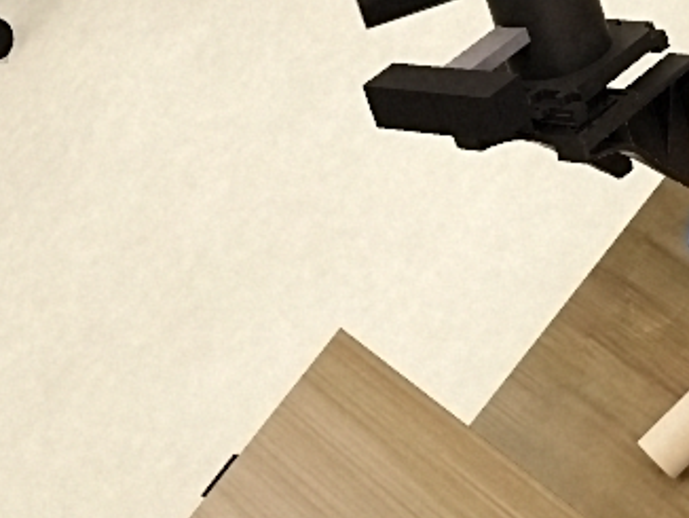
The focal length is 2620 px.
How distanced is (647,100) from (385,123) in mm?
137

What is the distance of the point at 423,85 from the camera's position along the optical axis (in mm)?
1325

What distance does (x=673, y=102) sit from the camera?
1.41 metres

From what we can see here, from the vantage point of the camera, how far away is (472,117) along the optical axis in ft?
4.28

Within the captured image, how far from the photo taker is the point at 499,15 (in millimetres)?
1357

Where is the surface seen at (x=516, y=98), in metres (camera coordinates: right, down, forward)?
(0.085, -0.080, 1.300)

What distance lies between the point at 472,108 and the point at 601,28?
4.17 inches

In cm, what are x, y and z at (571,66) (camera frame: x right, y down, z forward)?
(11.8, -10.0, 135.8)

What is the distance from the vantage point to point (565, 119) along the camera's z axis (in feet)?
4.40

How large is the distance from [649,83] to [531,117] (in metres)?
0.10

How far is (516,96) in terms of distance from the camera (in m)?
1.30

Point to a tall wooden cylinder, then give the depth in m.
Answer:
(685, 440), 1.456 m

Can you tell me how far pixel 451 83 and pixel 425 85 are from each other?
1.5 centimetres

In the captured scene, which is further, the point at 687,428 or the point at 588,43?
the point at 687,428

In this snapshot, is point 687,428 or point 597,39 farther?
point 687,428

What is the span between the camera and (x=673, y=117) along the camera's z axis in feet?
4.62

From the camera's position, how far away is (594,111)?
1352 millimetres

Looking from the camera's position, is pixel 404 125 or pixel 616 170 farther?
pixel 616 170
